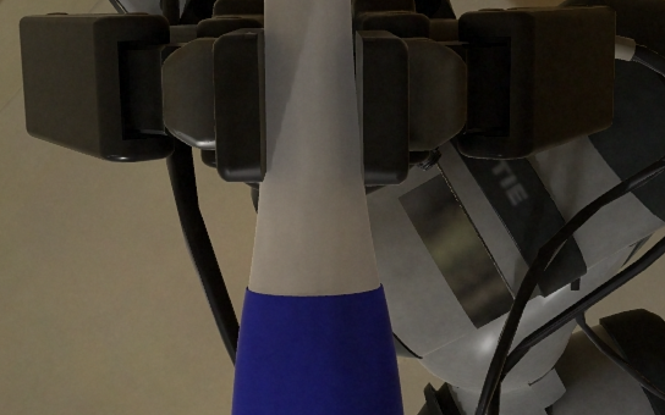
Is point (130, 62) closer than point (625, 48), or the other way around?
point (130, 62)

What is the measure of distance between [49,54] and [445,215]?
21.2 cm

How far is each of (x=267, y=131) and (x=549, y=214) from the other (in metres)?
0.249

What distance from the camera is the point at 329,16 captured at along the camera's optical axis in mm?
172

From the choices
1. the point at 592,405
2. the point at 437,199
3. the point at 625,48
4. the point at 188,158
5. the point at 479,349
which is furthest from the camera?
the point at 592,405

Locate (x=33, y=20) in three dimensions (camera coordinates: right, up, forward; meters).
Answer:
(-0.064, 0.040, 0.235)

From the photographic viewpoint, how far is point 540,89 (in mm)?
208

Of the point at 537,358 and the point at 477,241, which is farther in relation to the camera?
the point at 537,358

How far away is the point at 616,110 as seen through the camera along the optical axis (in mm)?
400

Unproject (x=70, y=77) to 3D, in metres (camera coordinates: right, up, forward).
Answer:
(-0.052, 0.026, 0.217)

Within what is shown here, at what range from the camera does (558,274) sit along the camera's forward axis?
0.426 metres

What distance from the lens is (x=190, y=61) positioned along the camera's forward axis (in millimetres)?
186

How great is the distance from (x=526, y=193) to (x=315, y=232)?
0.800 ft

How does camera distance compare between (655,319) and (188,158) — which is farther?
(655,319)

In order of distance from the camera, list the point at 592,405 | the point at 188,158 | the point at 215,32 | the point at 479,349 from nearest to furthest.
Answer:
the point at 215,32 < the point at 188,158 < the point at 479,349 < the point at 592,405

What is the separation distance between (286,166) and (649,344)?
0.630 meters

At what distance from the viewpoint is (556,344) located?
0.641m

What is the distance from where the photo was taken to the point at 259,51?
0.163 metres

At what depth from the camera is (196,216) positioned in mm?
268

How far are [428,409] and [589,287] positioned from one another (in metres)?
0.227

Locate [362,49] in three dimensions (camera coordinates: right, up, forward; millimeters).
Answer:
(4, 23, 160)

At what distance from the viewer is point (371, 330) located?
17.5cm

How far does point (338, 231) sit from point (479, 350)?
1.525ft
